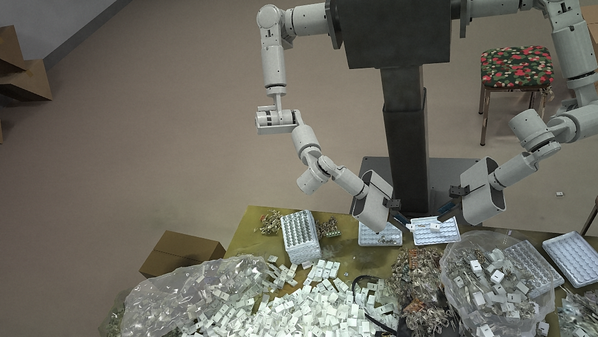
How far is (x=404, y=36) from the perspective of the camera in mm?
1106

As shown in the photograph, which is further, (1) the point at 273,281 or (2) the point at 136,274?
(2) the point at 136,274

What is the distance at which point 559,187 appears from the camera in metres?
1.935

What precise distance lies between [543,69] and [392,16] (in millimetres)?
1248

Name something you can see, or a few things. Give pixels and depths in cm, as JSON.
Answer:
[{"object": "stool", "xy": [521, 69], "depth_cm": 192.8}]

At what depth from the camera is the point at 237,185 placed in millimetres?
2569

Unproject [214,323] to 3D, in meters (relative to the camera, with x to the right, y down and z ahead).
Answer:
(-0.250, 0.454, 1.133)

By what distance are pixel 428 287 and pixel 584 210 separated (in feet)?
4.376

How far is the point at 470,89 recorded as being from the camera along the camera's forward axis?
2611mm

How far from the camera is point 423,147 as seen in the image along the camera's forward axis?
1.422 metres

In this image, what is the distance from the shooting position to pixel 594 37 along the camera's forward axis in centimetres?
200.5

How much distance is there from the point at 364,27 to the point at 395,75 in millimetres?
203

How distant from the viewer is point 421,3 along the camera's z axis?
1024 millimetres

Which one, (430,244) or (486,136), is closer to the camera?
(430,244)

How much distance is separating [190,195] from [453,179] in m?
1.681

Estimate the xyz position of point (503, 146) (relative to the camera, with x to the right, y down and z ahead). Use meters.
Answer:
(1.172, -0.125, 2.206)

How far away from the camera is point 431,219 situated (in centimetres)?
118.3
